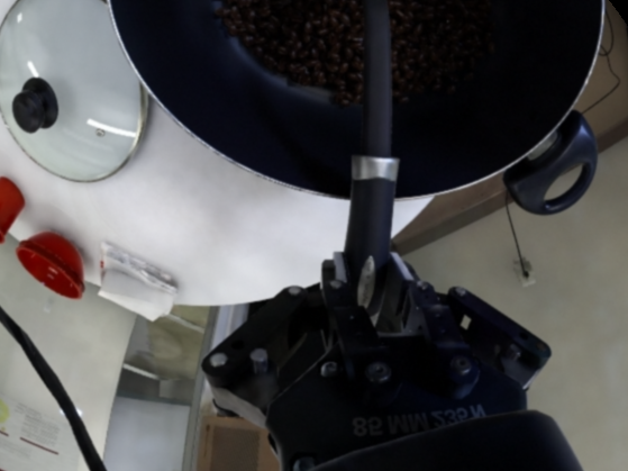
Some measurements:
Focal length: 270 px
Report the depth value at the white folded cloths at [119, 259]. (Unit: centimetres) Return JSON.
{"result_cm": 37.5}

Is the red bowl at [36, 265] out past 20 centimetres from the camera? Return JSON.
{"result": true}

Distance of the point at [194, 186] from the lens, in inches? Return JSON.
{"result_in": 11.1}

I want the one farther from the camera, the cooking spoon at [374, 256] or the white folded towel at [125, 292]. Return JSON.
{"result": "white folded towel"}

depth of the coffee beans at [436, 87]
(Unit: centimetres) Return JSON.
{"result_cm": 18.0}

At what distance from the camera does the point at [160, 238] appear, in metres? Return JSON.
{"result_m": 0.351}

